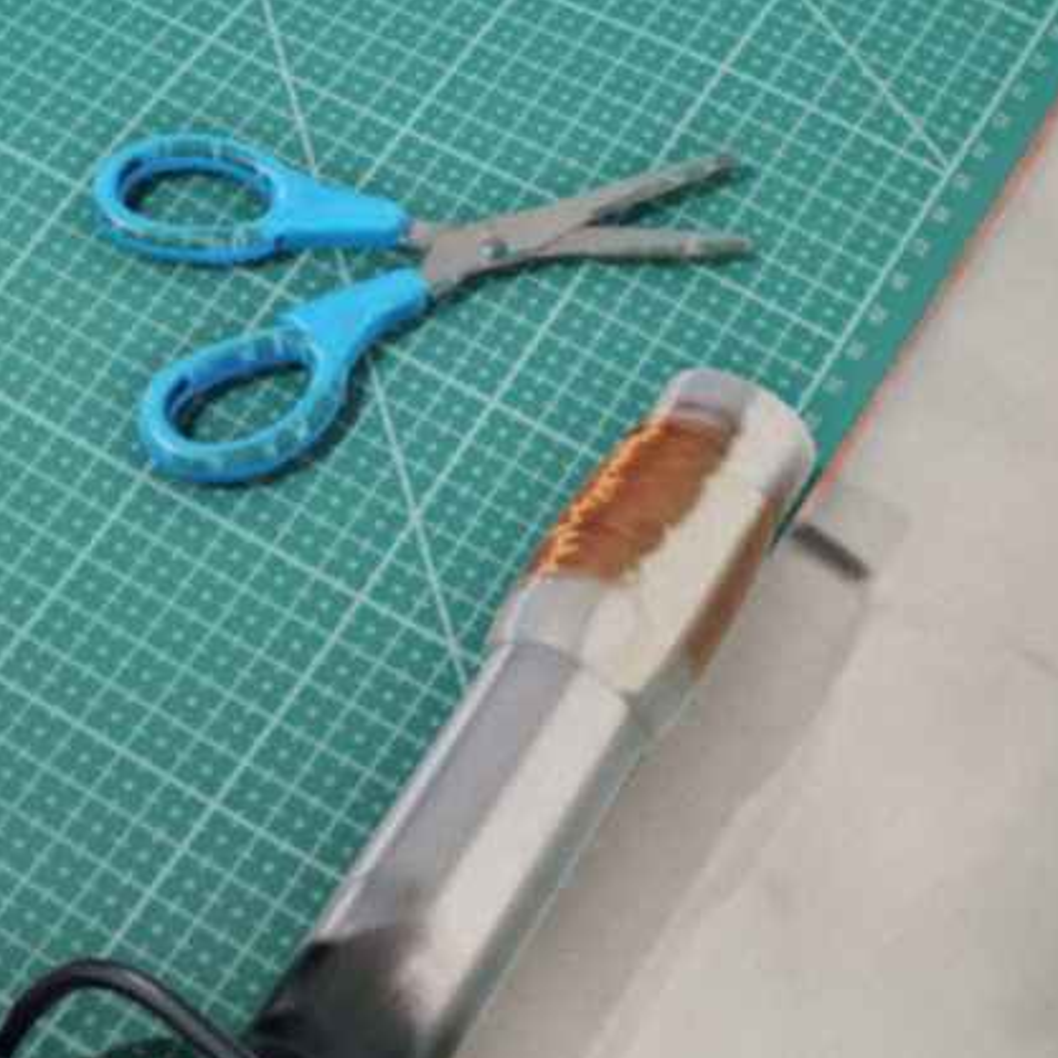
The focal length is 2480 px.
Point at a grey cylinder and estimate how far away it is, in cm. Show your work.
Position in the image: (666, 529)
Edge pixels: (459, 700), (613, 799)
Apparent size = √((613 - 459)² + (799 - 700)²) = 183 px
Actual size ≈ 3.2 cm
Distance from the camera = focal length · actual size / apparent size = 2480 · 3.2 / 183 = 43.4 cm
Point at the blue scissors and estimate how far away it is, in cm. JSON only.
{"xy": [534, 234], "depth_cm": 52.4}
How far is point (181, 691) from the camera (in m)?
0.476
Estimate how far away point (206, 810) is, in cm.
46.1
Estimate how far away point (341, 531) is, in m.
0.494
